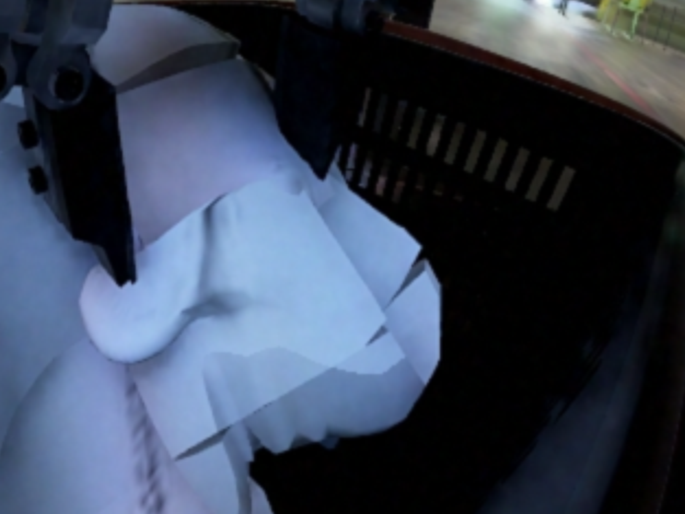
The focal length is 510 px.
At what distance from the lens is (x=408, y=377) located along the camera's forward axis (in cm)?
13.1

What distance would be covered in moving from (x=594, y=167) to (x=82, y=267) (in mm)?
193

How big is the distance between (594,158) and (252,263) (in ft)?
0.507

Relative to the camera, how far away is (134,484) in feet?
0.413

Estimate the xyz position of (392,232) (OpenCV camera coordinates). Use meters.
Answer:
(0.016, -0.007, 0.156)

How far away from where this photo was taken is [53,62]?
0.213 ft

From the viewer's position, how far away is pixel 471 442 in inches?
9.71

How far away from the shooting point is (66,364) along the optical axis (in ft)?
0.373

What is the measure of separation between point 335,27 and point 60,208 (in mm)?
77

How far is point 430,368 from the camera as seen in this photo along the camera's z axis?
0.488 feet

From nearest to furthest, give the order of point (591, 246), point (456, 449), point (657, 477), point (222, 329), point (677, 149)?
point (657, 477), point (222, 329), point (677, 149), point (591, 246), point (456, 449)

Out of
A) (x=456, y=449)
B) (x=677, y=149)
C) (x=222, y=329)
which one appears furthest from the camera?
(x=456, y=449)

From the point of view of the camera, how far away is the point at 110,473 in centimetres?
12.2

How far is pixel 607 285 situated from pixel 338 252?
0.403 feet

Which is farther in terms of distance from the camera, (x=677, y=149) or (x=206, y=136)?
(x=677, y=149)

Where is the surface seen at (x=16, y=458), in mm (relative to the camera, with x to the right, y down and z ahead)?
(-77, 49, 96)

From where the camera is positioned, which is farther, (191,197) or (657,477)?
(191,197)

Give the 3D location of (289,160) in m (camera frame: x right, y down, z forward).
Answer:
(-0.014, -0.026, 0.134)

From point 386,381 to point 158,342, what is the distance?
5.6 cm

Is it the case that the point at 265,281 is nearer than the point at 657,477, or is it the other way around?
the point at 657,477

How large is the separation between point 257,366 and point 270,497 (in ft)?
0.406

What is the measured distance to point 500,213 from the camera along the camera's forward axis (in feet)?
1.313

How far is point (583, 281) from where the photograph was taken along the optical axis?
204 millimetres
